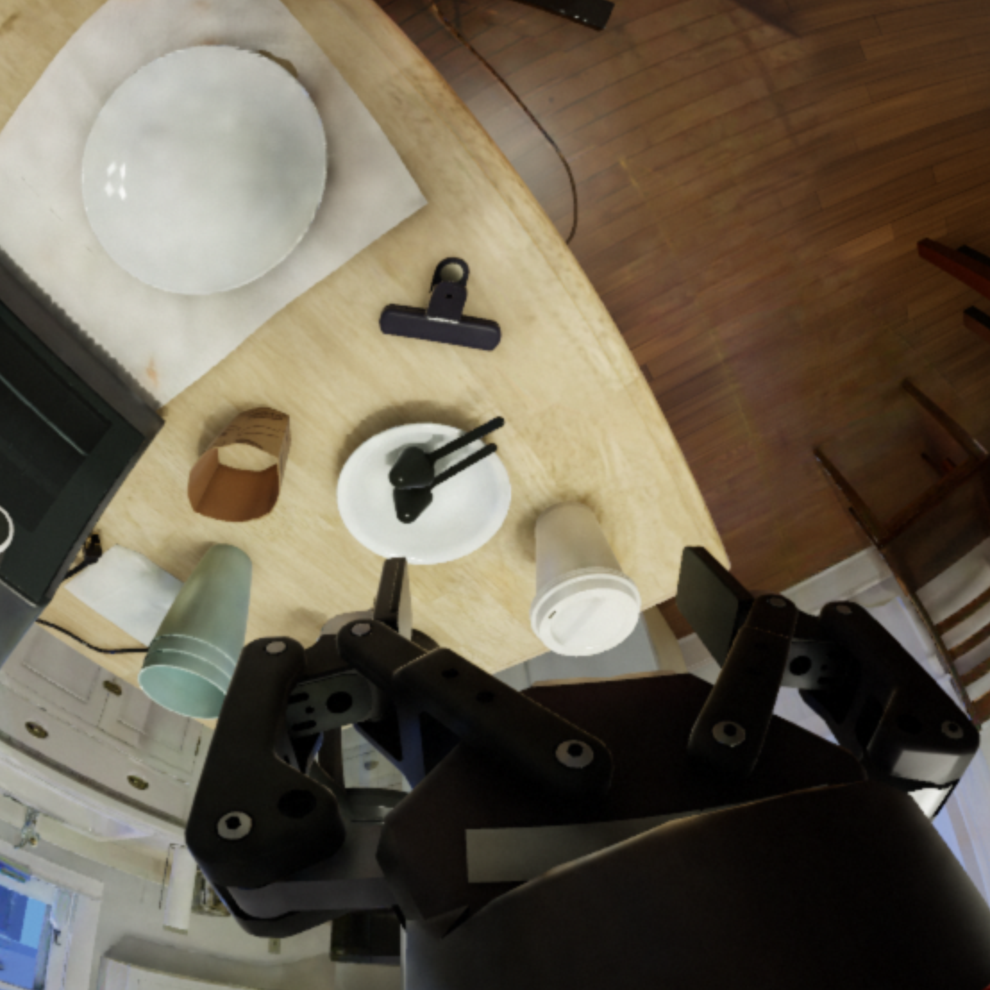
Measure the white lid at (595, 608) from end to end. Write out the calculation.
Actual span ~ 9.0 cm
Edge pixels: (530, 625), (639, 598)
Span in the image = sqrt((639 - 530)**2 + (625 - 598)**2) = 112 px
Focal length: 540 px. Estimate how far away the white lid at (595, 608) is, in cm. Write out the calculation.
Distance = focal length * actual span / span in the image = 540 * 9.0 / 112 = 43.4 cm
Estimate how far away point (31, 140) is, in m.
0.207
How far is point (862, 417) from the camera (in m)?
1.385
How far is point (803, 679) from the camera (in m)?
0.115
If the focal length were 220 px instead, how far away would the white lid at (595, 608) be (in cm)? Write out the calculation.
Distance = focal length * actual span / span in the image = 220 * 9.0 / 112 = 17.7 cm
